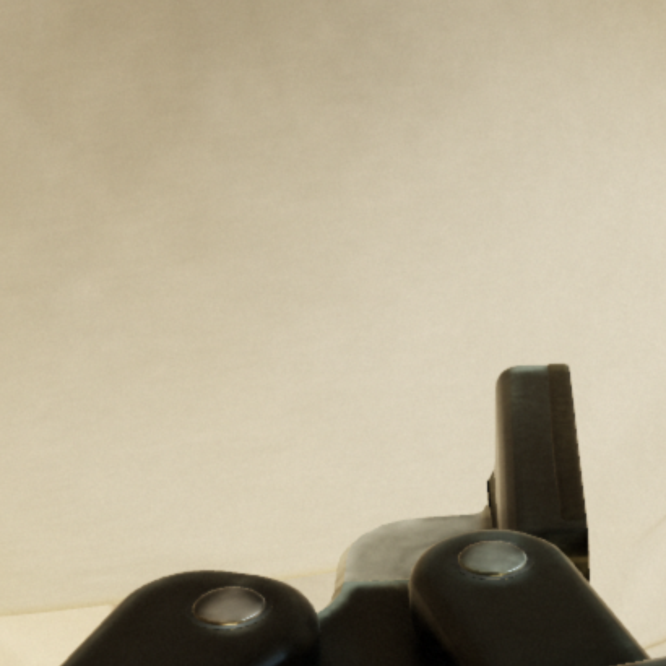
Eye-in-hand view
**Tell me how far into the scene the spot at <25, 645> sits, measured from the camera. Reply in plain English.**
I'd estimate 31.7 cm.

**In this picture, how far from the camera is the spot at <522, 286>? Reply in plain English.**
Its depth is about 25.1 cm.

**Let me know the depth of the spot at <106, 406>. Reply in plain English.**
Depth: 23.5 cm.

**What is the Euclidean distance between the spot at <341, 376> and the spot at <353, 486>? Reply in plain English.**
approx 1.6 cm

